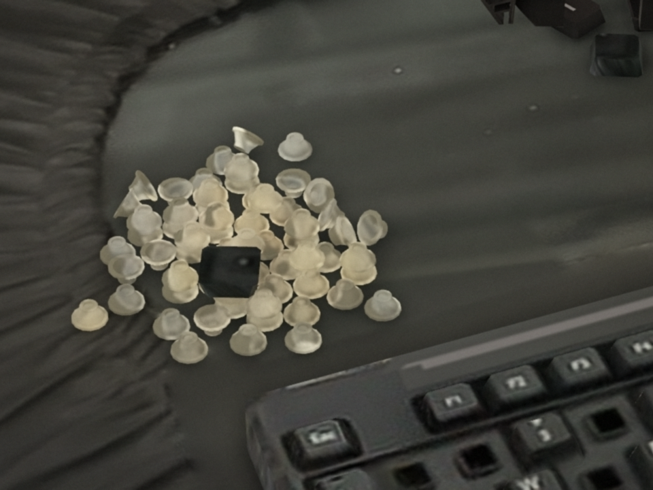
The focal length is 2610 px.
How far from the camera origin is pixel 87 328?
0.761 metres

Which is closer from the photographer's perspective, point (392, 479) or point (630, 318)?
point (392, 479)

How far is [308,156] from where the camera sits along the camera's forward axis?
0.821 meters

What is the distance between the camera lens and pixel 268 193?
0.792 meters

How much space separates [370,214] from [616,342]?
0.326 feet

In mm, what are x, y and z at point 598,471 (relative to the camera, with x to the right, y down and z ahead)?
(73, 61, 695)

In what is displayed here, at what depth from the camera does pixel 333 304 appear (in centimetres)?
76.8

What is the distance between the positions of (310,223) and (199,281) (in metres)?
0.048

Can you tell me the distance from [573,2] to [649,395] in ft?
0.671

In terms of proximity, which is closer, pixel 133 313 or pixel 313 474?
pixel 313 474

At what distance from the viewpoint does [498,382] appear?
0.714 meters

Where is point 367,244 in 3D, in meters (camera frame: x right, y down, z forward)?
(0.012, 0.000, 0.788)

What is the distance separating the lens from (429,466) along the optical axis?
0.698 metres

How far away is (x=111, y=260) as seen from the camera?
0.777 metres

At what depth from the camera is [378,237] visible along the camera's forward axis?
0.784 meters

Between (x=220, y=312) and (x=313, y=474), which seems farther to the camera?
(x=220, y=312)

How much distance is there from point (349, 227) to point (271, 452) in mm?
110
